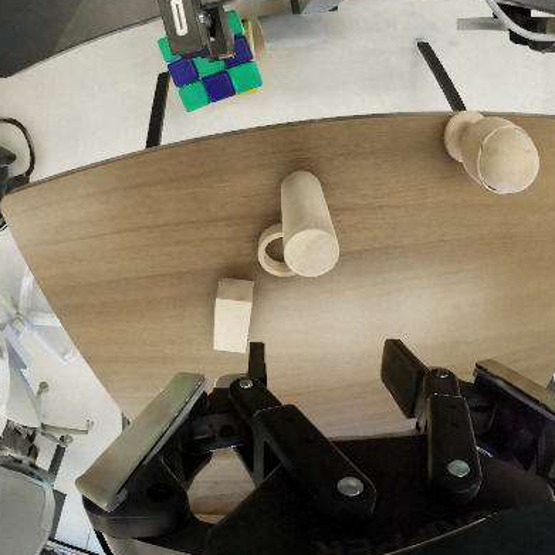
1. gripper has to go left to reach the wooden ring? Write 1 for yes and 0 for no.
1
2. I need the approach-axis distance from the fingertips to the wooden egg cup at x=467, y=139. Report lengths in cm.
4.9 cm
3. Give me the depth of the point at x=375, y=419. Report lengths in cm.
44.4 cm
